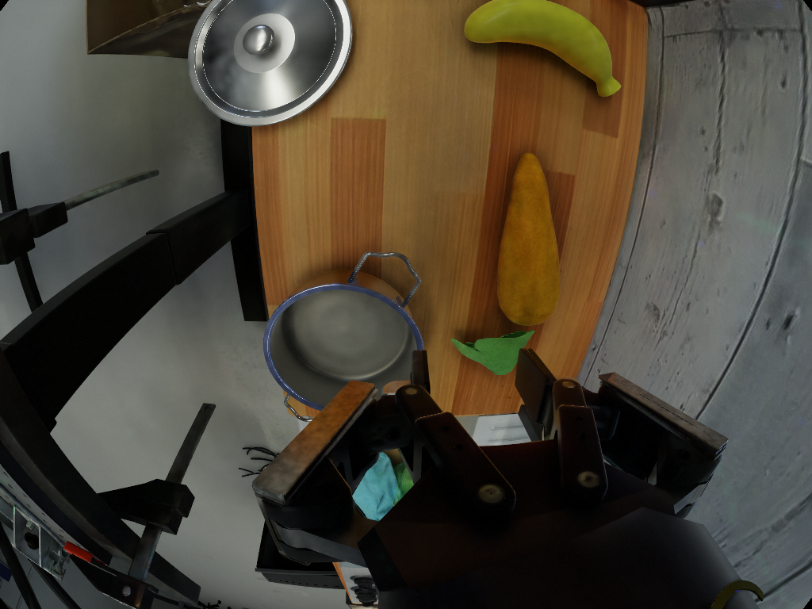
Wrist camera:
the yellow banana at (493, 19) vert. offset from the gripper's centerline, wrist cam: 17.6 cm up.
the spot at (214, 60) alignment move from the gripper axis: 14.3 cm left; 17.0 cm up.
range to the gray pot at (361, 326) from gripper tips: 8.8 cm.
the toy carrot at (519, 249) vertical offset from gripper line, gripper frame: 5.4 cm up.
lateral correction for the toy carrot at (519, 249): Right.
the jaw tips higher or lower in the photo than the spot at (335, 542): Higher.
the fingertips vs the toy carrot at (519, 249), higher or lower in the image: Lower.
